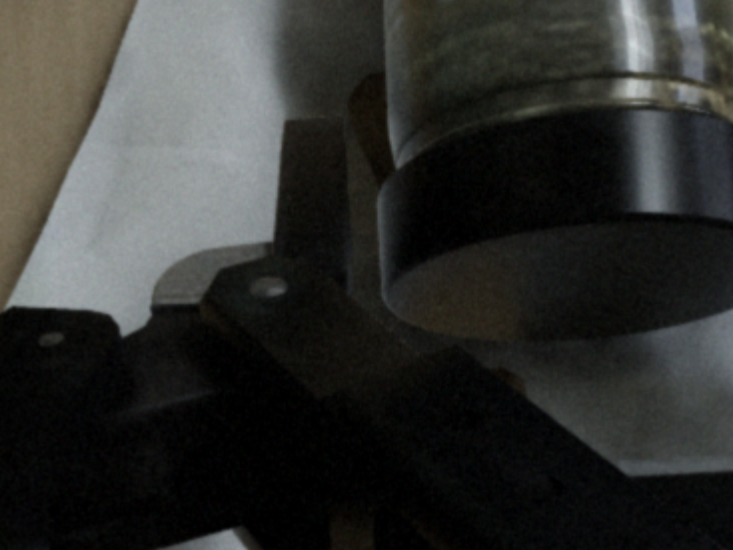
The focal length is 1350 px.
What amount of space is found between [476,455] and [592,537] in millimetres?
11

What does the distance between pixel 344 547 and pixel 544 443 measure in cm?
2.2

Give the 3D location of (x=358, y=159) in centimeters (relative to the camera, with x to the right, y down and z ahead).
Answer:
(-0.1, -1.8, 20.5)

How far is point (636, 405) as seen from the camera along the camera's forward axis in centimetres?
19.2

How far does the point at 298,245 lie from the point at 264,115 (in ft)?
0.222

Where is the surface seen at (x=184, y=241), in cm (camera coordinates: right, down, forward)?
(-2.5, -0.5, 18.8)

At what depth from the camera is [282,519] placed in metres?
0.126

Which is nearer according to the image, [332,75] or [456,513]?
[456,513]

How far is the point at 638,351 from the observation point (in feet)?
0.639

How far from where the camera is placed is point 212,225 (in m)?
0.188

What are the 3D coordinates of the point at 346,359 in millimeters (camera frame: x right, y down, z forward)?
(-2, 7, 107)

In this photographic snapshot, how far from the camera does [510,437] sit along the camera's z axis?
0.091 metres

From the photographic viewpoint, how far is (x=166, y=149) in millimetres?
193

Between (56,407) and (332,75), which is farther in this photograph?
(332,75)

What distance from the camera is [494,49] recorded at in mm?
157

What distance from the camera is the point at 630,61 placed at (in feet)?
0.504

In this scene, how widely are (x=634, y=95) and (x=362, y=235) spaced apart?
0.185 feet

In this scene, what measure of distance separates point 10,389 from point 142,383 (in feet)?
0.042

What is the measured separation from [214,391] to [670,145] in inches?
2.45

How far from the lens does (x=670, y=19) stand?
0.156 m
